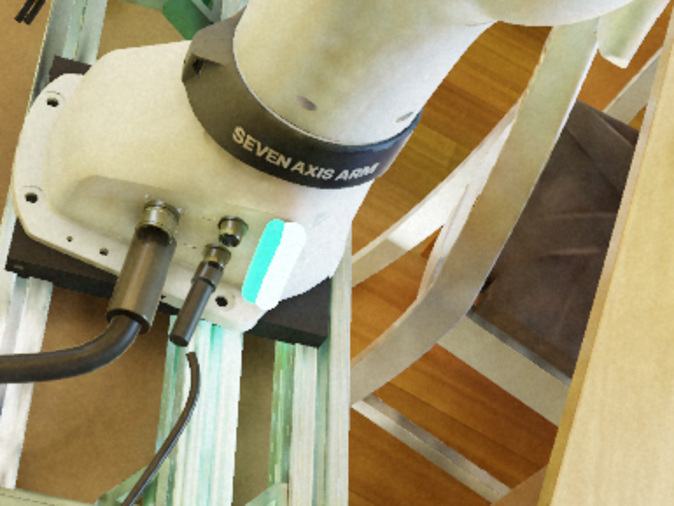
### Give me the depth of the surface at <449, 317>.
1.21 meters.

### Depth reading at the surface at <391, 191>?
1.92 meters.

### Could you estimate how far the surface at <555, 379> is from the camera?
1.20 meters.

### What's the distance to the surface at <541, 447> from the camera position?
1.75 meters.

### How much distance separates the camera from the surface at <219, 191>?
0.64 meters.

### please estimate depth for the surface at <648, 391>
0.85 meters.

